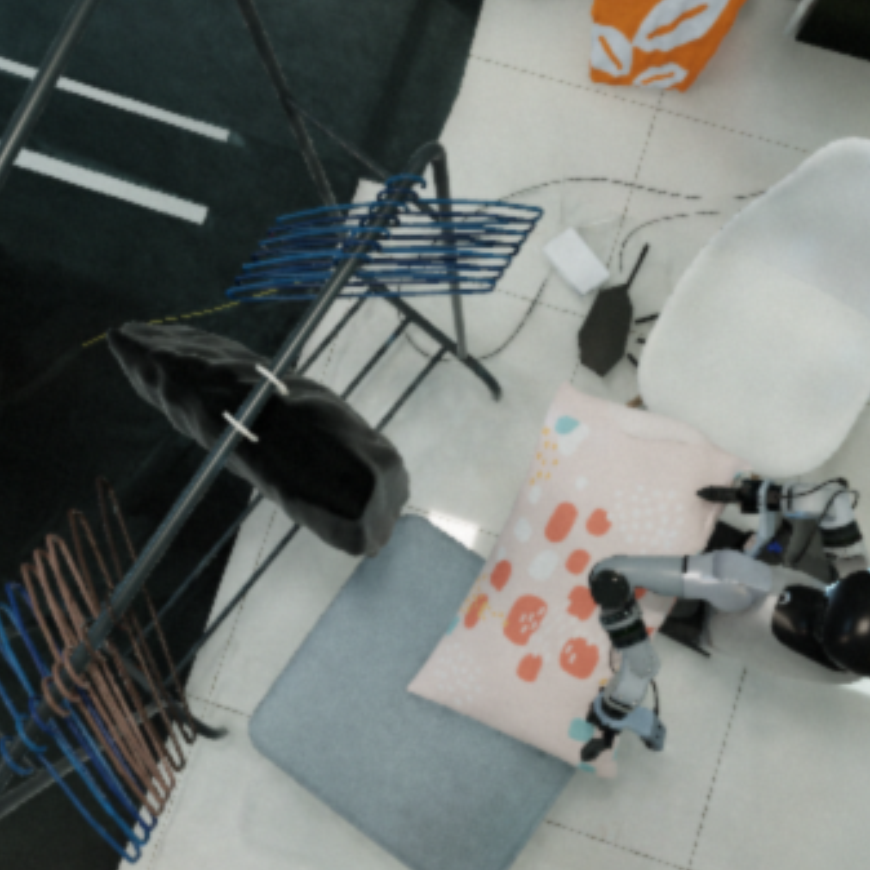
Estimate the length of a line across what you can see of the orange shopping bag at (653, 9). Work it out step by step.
Real span ≈ 34.5 cm
Edges: (593, 4), (735, 18)
Span in the image = √((735 - 593)² + (18 - 4)²) = 143 px
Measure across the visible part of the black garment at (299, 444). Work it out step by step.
Real span ≈ 52.2 cm
Edges: (145, 322), (395, 521)
Span in the image = √((395 - 145)² + (521 - 322)²) = 320 px
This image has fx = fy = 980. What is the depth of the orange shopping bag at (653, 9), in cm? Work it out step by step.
Depth = focal length × real span / span in the image = 980 × 34.5 / 143 = 236.4 cm
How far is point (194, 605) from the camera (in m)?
2.408
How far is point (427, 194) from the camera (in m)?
2.566
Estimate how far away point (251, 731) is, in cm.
200.2
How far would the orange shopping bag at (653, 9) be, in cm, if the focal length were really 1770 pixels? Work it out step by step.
Depth = focal length × real span / span in the image = 1770 × 34.5 / 143 = 427.0 cm
